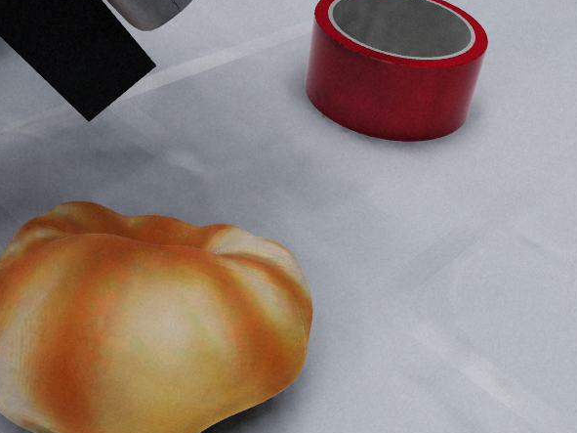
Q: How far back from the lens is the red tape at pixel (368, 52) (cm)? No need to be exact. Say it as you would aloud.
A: forty centimetres
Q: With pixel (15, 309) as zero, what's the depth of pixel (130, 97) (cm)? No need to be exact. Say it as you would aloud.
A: seventeen centimetres
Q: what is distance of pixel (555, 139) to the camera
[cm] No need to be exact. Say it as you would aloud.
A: forty-four centimetres
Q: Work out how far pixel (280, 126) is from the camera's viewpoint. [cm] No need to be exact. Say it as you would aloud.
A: forty-two centimetres
